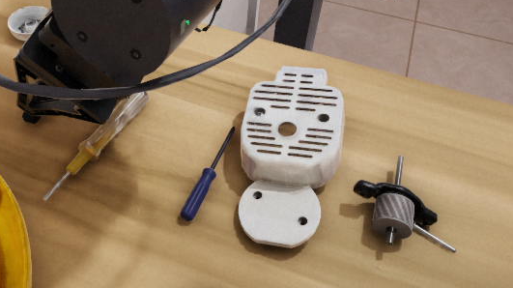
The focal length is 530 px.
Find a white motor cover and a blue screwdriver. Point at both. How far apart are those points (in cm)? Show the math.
White motor cover: at (277, 193), depth: about 35.6 cm
Blue screwdriver: at (203, 186), depth: about 36.2 cm
Difference across the image: about 5.1 cm
Depth difference = 36.2 - 35.6 = 0.6 cm
Straight-line distance = sqrt(difference across the image^2 + depth difference^2) = sqrt(5.1^2 + 0.6^2) = 5.1 cm
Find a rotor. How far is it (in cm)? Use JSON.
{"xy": [403, 203], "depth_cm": 33.7}
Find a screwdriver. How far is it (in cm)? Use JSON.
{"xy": [99, 136], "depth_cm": 38.4}
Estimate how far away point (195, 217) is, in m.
0.356
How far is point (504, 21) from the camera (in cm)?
189.9
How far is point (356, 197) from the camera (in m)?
0.368
